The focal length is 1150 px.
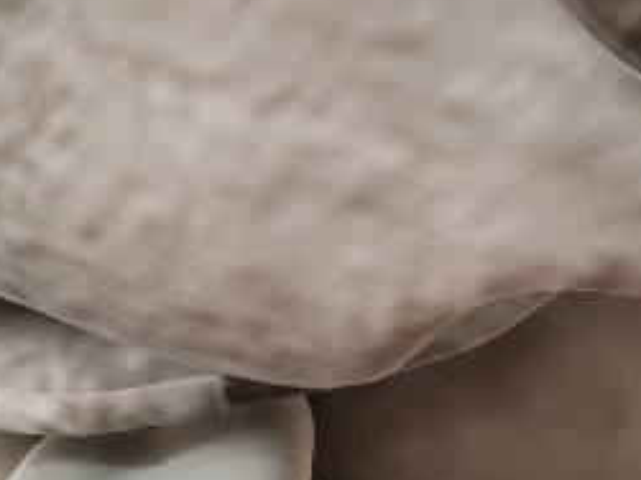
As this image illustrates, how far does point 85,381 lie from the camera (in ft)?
0.482

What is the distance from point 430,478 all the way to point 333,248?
77 mm

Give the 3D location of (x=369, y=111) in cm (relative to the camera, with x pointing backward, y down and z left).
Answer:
(-10.0, -1.1, -0.4)

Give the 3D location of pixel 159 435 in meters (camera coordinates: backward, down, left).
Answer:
(-0.164, 0.027, 0.023)

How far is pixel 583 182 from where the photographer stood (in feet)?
0.349

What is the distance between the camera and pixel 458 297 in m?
0.109

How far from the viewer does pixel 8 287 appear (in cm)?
12.0

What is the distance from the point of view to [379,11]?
0.102 meters

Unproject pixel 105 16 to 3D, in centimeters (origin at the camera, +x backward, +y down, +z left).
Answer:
(-10.2, -2.0, 1.9)

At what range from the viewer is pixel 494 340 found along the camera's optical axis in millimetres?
166

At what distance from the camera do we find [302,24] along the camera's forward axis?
0.101 meters

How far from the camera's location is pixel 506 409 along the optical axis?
168mm

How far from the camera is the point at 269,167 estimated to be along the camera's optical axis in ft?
0.326
